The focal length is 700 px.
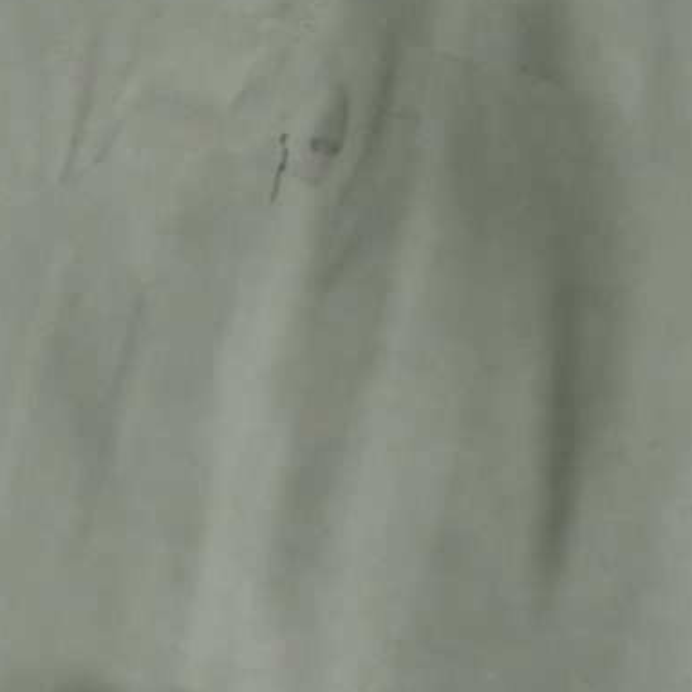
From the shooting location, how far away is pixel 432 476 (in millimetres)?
160

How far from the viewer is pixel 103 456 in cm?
16.6

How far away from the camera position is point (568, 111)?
18.1 centimetres

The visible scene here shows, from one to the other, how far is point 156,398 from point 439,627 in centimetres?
8.8

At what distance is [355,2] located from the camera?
19.4 cm

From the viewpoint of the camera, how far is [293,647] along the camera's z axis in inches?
5.99

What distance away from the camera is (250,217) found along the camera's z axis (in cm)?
17.8

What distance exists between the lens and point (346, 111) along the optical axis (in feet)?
0.604

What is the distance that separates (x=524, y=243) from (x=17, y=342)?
0.136 meters

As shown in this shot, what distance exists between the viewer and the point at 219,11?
196 millimetres

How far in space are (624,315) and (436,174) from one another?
0.060 m

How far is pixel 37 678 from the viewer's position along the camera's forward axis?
0.502 ft

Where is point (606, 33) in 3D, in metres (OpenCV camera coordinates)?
(0.077, -0.096, 0.187)

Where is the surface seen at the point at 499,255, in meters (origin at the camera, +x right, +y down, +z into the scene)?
(0.038, -0.023, 0.172)

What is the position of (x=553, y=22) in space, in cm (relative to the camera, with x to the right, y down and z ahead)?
(6.1, -9.8, 18.9)
